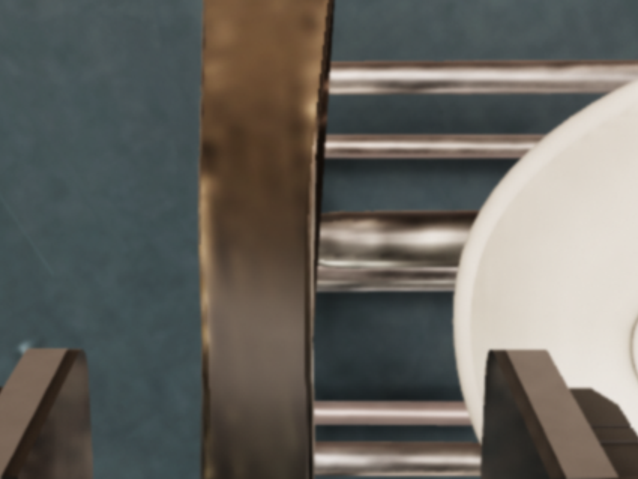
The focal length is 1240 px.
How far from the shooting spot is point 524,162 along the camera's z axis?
195 mm

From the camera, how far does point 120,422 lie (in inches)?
21.79

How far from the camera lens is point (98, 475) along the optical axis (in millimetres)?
552

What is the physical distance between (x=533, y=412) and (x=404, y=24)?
0.45m

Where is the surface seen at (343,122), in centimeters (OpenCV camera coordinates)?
(1.1, -5.3, 56.1)

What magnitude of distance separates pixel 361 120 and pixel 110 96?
4.47 inches

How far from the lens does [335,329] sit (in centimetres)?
55.7

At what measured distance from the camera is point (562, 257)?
0.645 ft

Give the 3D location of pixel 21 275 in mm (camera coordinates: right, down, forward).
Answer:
(-134, 16, 555)

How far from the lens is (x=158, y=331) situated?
55.5 centimetres

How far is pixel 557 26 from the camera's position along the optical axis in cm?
56.5

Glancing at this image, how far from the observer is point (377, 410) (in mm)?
531

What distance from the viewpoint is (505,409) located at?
143 millimetres

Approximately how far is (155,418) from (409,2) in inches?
8.62

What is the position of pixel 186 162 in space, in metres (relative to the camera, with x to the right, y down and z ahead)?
(-0.060, -0.034, 0.559)
